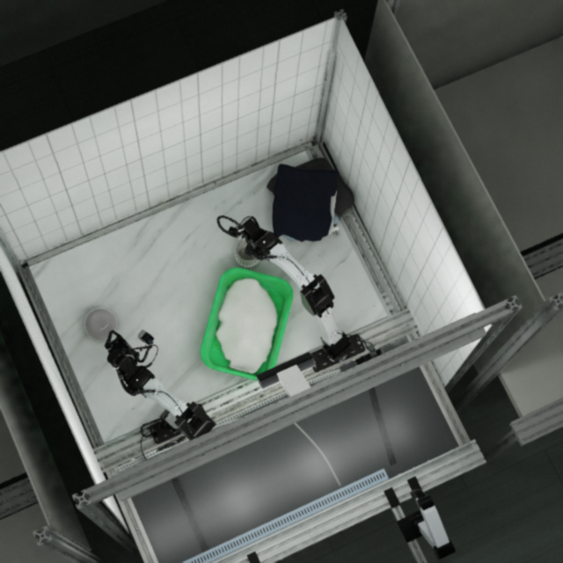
the green container at x=212, y=349 depth from viewpoint (cm):
442
the pale purple bowl at x=96, y=325 depth from viewpoint (cm):
438
the point at x=32, y=127 depth from viewpoint (cm):
544
the point at x=103, y=92 depth from viewpoint (cm):
550
the point at x=507, y=158 depth from viewpoint (cm):
467
the point at x=213, y=102 depth from viewpoint (cm):
395
